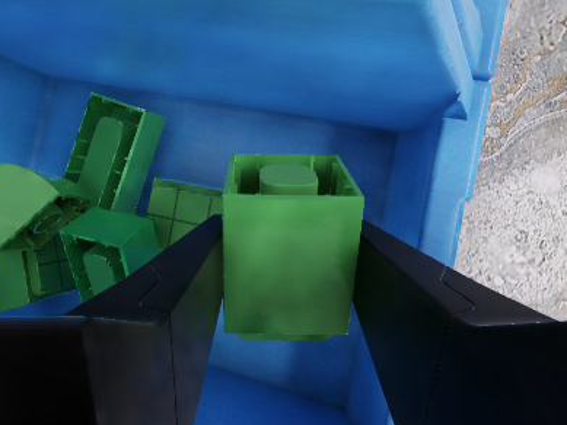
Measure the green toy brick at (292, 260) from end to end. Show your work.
Actual size ≈ 5.1 cm
Edge pixels: (292, 154), (292, 340)
Size in pixels = 340 - 154 = 186 px
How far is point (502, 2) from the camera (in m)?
0.12
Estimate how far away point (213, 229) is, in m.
0.09
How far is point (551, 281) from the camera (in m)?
0.16
